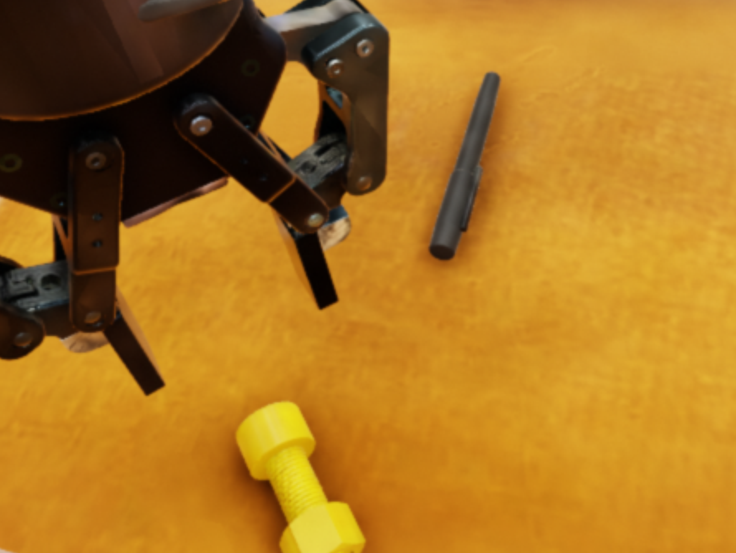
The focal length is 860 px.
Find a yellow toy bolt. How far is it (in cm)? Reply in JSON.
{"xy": [278, 437], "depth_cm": 34.4}
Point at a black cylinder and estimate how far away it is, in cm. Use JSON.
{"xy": [460, 214], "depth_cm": 43.4}
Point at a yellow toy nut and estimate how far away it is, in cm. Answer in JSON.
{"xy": [333, 522], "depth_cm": 32.3}
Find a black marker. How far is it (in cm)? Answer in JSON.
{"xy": [473, 151], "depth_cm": 46.4}
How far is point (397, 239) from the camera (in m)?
0.445
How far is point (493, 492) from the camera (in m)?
0.351
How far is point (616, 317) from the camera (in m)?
0.401
